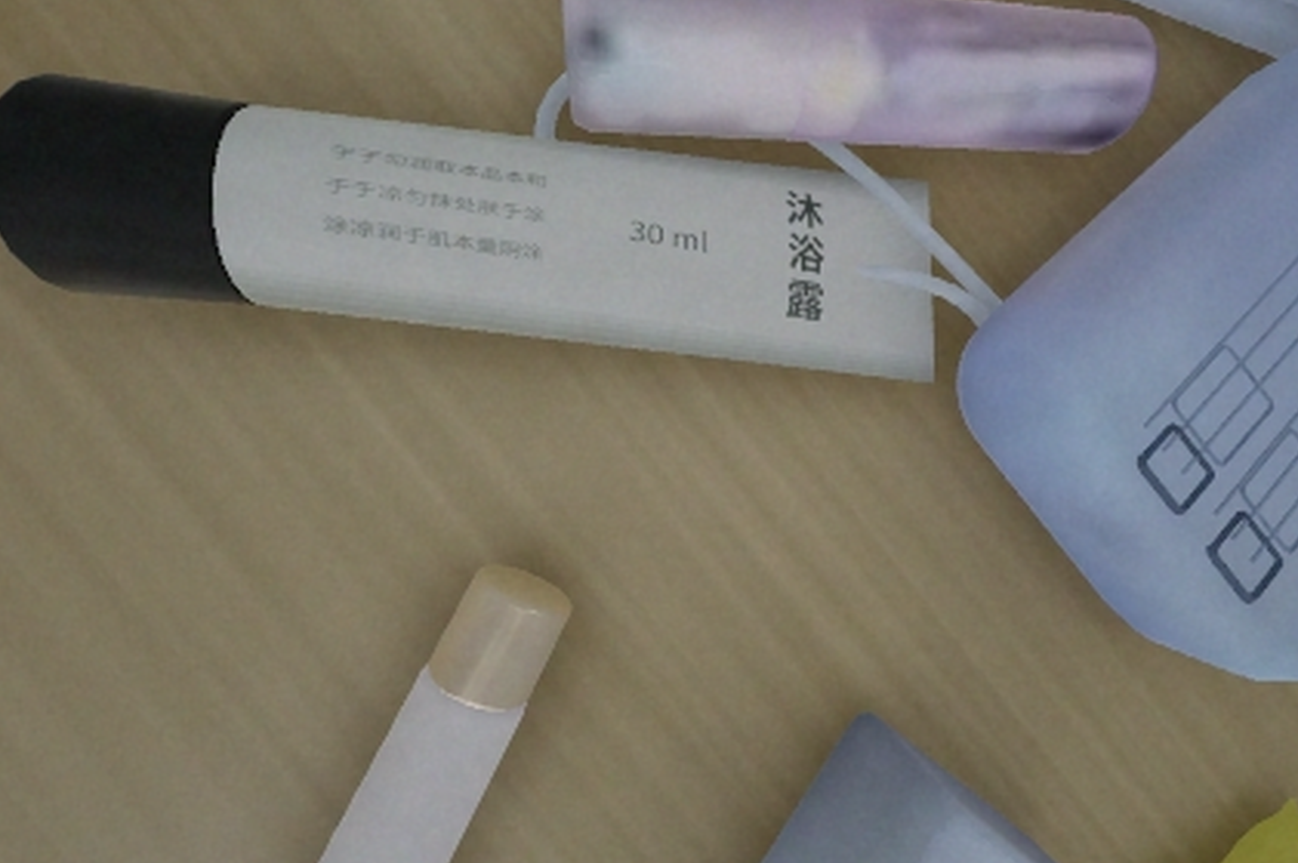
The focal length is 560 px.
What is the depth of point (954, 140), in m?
0.092
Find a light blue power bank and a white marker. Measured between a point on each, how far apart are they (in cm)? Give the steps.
Light blue power bank: at (1247, 454), depth ≈ 7.5 cm
White marker: at (390, 821), depth ≈ 6.3 cm
Offset in the image plane ≈ 11.5 cm
Depth offset = 7.5 - 6.3 = 1.2 cm
Straight-line distance = √(offset in the image plane² + depth offset²) = √(11.5² + 1.2²) = 11.6 cm
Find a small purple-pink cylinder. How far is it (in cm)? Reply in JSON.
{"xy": [1059, 69], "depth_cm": 8.5}
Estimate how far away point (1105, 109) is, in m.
0.090
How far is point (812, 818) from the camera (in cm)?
7.9
